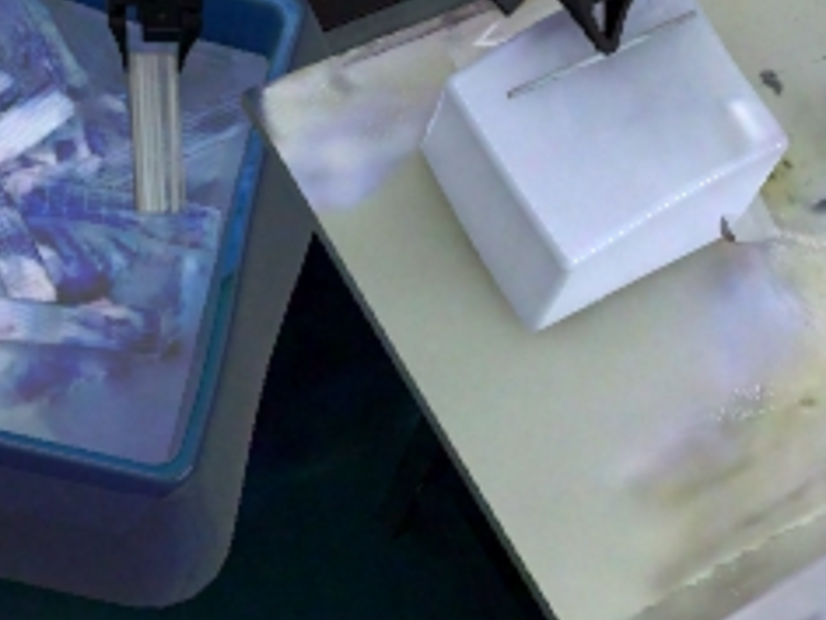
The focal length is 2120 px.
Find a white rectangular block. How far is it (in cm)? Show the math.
Pixel: (603, 208)
Endpoints: (466, 230), (745, 80)
Apparent size = sqrt((745 - 466)**2 + (230 - 80)**2) = 317 px
Physical size ~ 30.4 cm
Distance = focal length * physical size / apparent size = 2120 * 30.4 / 317 = 203.3 cm
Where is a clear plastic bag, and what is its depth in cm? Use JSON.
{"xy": [162, 176], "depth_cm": 231.8}
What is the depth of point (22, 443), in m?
2.169
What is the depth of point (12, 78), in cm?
240.3
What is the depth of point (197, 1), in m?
2.332
